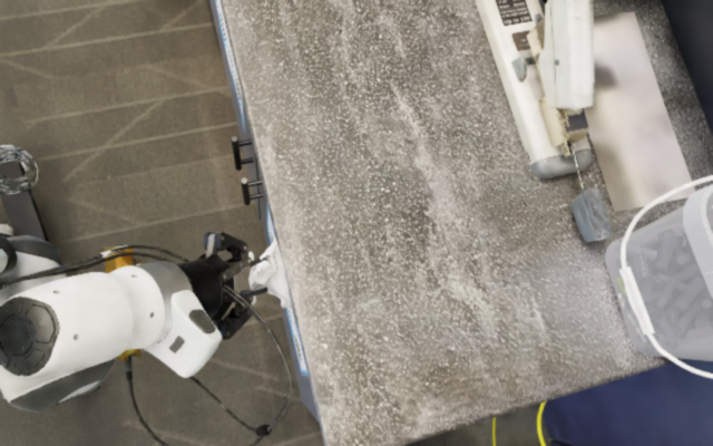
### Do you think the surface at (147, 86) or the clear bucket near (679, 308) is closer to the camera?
the clear bucket near (679, 308)

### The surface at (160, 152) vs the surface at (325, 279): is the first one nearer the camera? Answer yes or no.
no

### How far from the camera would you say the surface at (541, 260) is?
773 millimeters, roughly.

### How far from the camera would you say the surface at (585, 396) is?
It's roughly 1361 millimeters from the lens.

